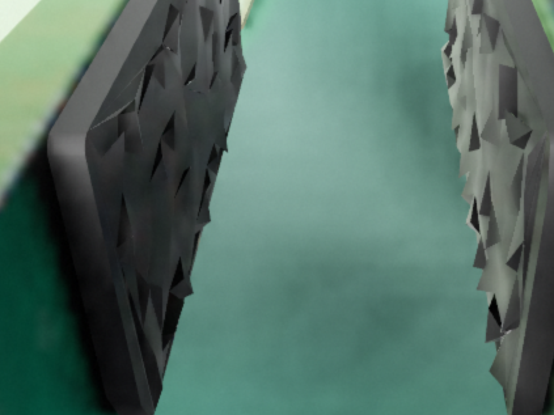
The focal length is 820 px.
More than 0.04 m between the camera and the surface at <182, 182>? Yep
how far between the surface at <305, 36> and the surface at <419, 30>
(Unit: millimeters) 20 mm
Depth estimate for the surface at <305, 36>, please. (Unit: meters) 0.144 m
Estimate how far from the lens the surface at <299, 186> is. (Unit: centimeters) 14.8 cm
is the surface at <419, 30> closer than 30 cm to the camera Yep
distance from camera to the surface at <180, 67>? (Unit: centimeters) 6.3 cm
